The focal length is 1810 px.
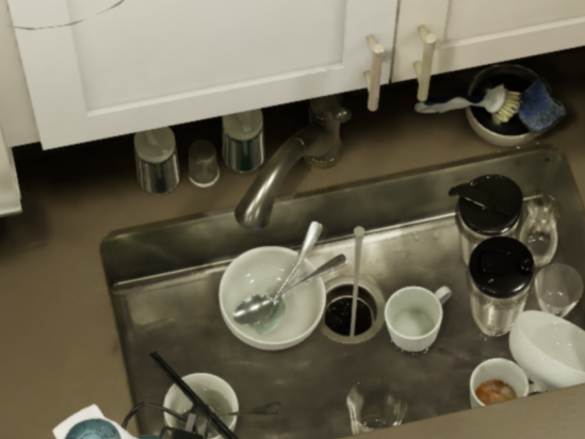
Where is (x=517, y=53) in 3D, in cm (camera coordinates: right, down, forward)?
(26.8, -19.7, 214.9)

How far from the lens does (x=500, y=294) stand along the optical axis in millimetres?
2631

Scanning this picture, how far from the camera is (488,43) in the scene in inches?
83.15

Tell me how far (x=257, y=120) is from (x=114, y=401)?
454 millimetres

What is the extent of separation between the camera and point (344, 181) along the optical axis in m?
2.729

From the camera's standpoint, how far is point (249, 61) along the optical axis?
6.692ft

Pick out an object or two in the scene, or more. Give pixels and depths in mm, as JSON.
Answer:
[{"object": "white bowl", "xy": [259, 323], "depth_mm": 2773}]

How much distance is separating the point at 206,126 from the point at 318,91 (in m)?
0.669

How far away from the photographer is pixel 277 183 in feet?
8.279

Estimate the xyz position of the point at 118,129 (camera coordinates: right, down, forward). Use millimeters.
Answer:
(-199, -103, 2094)

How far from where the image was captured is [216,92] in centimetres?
207.0

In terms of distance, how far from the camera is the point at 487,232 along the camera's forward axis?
8.837ft

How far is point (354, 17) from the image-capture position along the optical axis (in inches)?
78.60

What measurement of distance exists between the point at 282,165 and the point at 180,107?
46.6cm
